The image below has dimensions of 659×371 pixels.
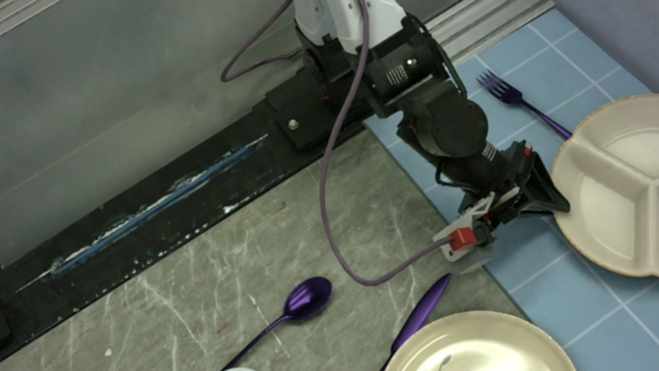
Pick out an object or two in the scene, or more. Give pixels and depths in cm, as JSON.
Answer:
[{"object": "purple utensil", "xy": [513, 94], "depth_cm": 115.8}, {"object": "purple spoon", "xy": [306, 300], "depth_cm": 107.3}]

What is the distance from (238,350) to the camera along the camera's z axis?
1060 millimetres

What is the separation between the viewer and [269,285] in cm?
109.7

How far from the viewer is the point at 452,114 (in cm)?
87.7

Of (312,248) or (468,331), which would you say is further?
(312,248)

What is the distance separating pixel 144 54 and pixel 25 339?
0.45 meters

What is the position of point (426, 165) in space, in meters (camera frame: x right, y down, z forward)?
(0.117, -0.025, 1.137)

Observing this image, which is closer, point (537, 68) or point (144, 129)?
point (537, 68)

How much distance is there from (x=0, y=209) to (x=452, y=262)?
25.38 inches

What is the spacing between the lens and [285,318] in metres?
1.06

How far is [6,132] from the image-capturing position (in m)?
1.33

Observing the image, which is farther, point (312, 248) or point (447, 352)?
point (312, 248)

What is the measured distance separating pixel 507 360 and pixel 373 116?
1.218ft

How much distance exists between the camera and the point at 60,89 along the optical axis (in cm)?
135.4

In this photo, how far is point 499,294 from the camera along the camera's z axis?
1.02 m

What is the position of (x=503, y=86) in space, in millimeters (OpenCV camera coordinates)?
(218, -124, 1175)

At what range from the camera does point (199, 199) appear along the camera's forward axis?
118.7 centimetres

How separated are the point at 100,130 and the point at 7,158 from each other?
138mm
